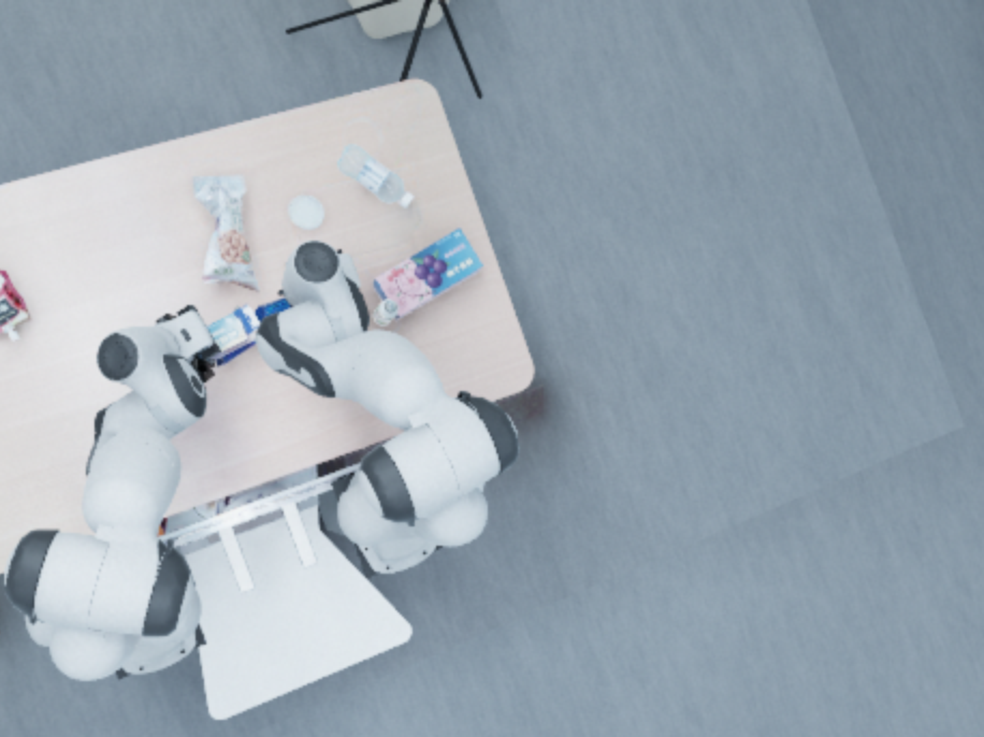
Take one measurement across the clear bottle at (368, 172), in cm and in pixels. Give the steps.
Actual size ≈ 14.8 cm
Edges: (341, 153), (403, 196)
Apparent size = √((403 − 341)² + (196 − 153)²) = 75 px
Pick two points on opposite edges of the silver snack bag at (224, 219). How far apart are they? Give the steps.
Actual size ≈ 21.5 cm
Edges: (220, 176), (230, 283)
Apparent size = √((230 − 220)² + (283 − 176)²) = 107 px
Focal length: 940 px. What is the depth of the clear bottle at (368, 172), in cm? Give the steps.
Depth = focal length × actual size / apparent size = 940 × 14.8 / 75 = 185.5 cm
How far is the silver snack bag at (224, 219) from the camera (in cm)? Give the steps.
Depth = focal length × actual size / apparent size = 940 × 21.5 / 107 = 188.9 cm
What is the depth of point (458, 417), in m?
1.223
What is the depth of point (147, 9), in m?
2.575
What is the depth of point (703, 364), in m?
2.847
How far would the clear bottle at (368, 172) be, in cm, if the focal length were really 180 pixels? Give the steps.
Depth = focal length × actual size / apparent size = 180 × 14.8 / 75 = 35.5 cm
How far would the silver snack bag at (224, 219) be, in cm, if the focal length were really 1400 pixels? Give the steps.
Depth = focal length × actual size / apparent size = 1400 × 21.5 / 107 = 281.3 cm
